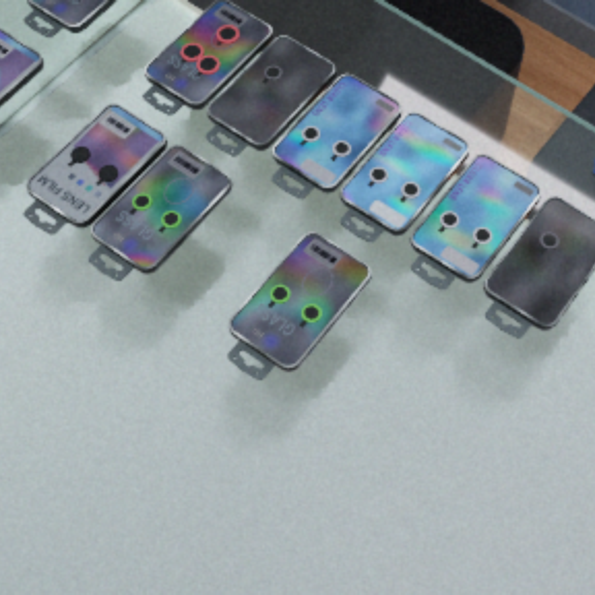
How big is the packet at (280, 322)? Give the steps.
Real size: about 10.7 cm
Opposite edges: (241, 371), (342, 249)
Size in the image = sqrt((342 - 241)^2 + (371 - 249)^2) = 158 px
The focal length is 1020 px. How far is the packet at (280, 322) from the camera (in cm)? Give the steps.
Depth = focal length * real size / size in the image = 1020 * 10.7 / 158 = 69.1 cm
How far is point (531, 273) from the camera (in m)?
0.68
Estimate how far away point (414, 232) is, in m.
0.69
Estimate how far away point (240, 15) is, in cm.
77.4
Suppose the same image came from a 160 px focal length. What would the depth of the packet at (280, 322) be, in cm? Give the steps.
Depth = focal length * real size / size in the image = 160 * 10.7 / 158 = 10.8 cm
